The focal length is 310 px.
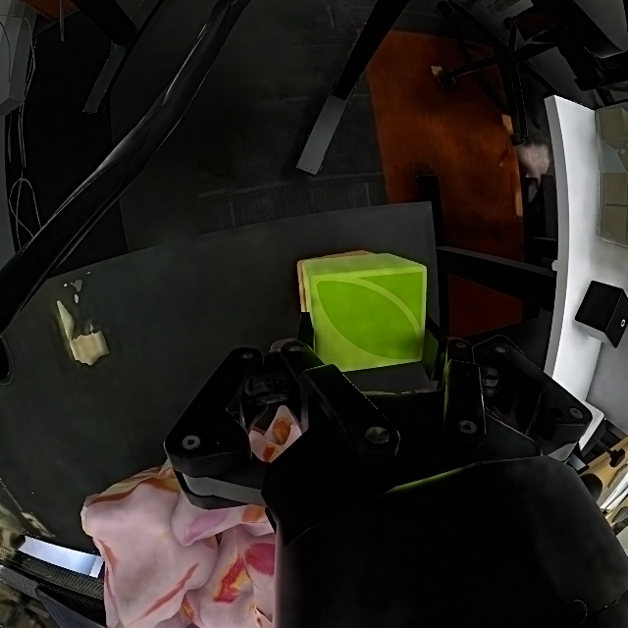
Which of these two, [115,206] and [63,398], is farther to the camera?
[115,206]

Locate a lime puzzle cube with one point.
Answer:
(361, 295)

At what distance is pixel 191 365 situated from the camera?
266 millimetres

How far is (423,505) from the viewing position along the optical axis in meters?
0.036

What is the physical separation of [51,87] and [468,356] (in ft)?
5.076

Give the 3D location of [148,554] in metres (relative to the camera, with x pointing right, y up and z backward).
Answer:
(-0.103, -0.150, -0.130)

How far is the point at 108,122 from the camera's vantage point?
0.767m

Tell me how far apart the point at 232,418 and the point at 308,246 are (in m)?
0.186

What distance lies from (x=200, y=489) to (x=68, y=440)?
363 millimetres

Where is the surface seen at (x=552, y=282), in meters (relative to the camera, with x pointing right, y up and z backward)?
(0.454, 0.061, -0.460)

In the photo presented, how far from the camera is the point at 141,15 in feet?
1.857

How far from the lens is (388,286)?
13.6cm

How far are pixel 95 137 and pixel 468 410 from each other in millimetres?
1263

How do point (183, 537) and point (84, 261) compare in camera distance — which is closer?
point (183, 537)

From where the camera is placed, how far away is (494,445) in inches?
2.83

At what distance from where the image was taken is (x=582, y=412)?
0.244ft

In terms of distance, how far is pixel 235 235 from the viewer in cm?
23.7

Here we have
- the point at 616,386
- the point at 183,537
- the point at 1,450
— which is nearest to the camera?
the point at 183,537
